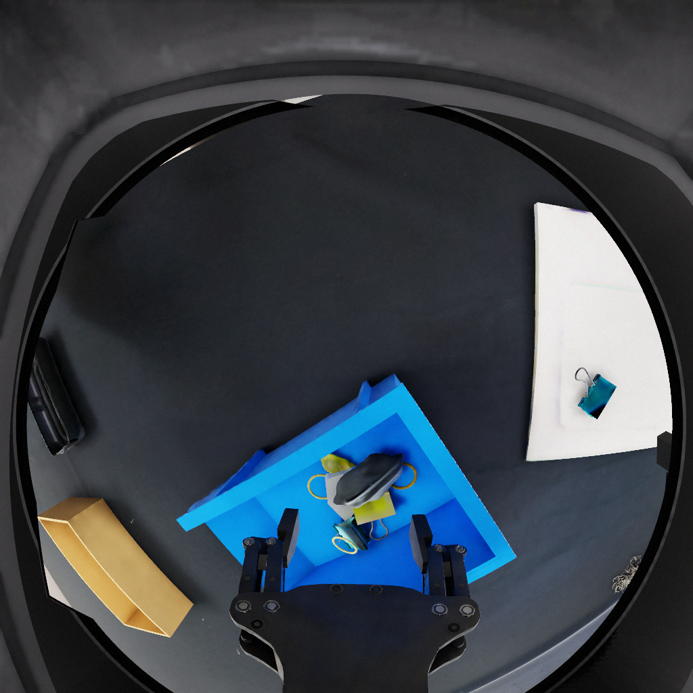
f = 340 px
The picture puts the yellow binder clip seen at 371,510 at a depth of 20.7 cm.
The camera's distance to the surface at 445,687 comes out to 23.6 cm.
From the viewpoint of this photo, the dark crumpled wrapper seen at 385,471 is 20.3 cm away.
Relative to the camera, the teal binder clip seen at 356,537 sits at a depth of 20.9 cm.
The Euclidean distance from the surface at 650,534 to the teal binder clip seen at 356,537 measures 28.8 cm.
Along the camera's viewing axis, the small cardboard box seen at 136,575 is 22.7 cm out.
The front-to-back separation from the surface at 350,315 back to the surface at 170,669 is 7.1 cm.
